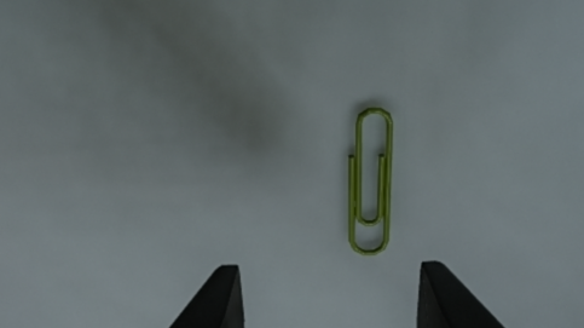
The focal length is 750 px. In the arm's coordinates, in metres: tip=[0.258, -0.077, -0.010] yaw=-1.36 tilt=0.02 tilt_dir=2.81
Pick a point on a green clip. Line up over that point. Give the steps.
Green clip: pixel (383, 209)
Where the gripper would land: (327, 188)
Error right in the picture ≈ 0.009 m
Error up in the picture ≈ -0.004 m
Picture right, in the arm's axes = (cos(yaw), sin(yaw)) = (cos(-1.36), sin(-1.36)) = (0.209, -0.978)
Picture up, in the arm's axes = (-sin(yaw), cos(yaw)) = (0.978, 0.209)
Move = error right * picture right + error up * picture up = 0.009 * (0.209, -0.978) + (-0.004) * (0.978, 0.209) = (-0.002, -0.010) m
Goal = tip + move = (0.258, -0.077) + (-0.002, -0.010) = (0.256, -0.087) m
Distance to move = sqrt((-0.002)^2 + (-0.010)^2) = 0.010 m
Lined up before moving (within 0.02 m)? 0.010 < 0.02, so yes
